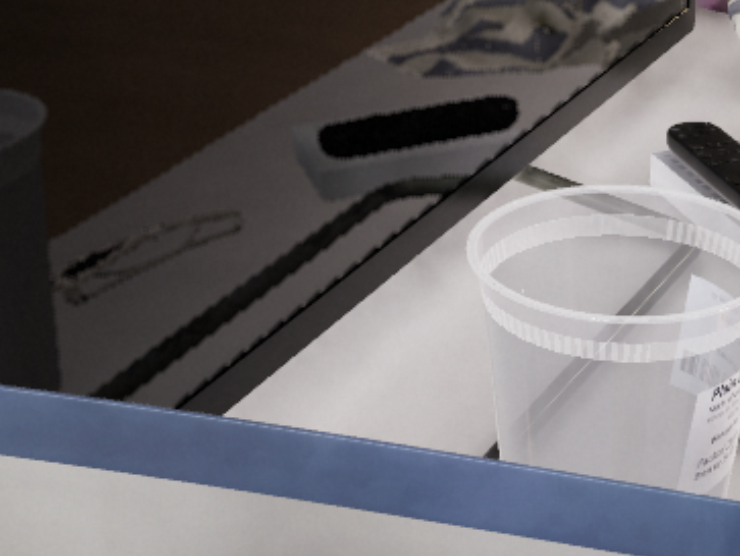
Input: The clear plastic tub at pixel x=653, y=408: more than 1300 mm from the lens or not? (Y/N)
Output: N
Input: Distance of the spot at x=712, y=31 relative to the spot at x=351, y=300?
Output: 563 mm
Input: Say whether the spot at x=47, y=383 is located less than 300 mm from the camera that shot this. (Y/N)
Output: N
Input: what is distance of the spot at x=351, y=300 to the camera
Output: 837 mm
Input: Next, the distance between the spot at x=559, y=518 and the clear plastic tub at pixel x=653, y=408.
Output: 136 mm
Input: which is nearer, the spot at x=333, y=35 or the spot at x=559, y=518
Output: The spot at x=559, y=518
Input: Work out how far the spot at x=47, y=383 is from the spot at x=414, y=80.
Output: 281 mm
